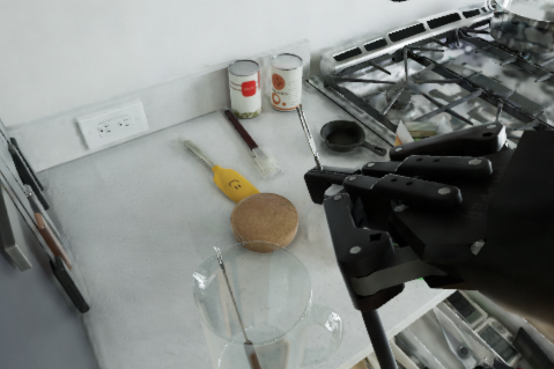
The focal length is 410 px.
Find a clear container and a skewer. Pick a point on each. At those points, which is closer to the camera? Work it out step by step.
Clear container: pixel (268, 314), depth: about 56.5 cm
Skewer: pixel (383, 342), depth: about 29.9 cm
Comparison: 29.9 < 56.5
Closer to the camera: skewer
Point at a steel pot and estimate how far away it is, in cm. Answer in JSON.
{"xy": [512, 22], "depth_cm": 108.3}
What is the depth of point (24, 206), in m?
0.470
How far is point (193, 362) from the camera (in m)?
0.560
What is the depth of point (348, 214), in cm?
18.7
